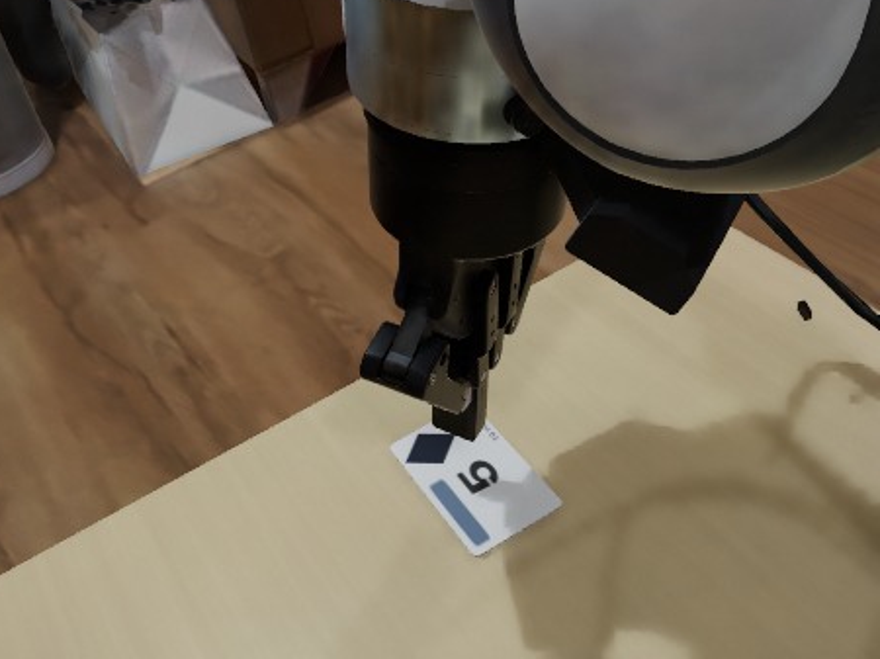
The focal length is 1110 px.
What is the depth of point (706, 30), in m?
0.199
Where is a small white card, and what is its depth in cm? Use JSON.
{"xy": [495, 505], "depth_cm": 50.9}
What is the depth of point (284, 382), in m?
1.301
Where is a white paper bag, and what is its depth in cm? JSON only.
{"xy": [178, 71], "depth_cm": 173.1}
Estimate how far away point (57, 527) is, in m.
1.196
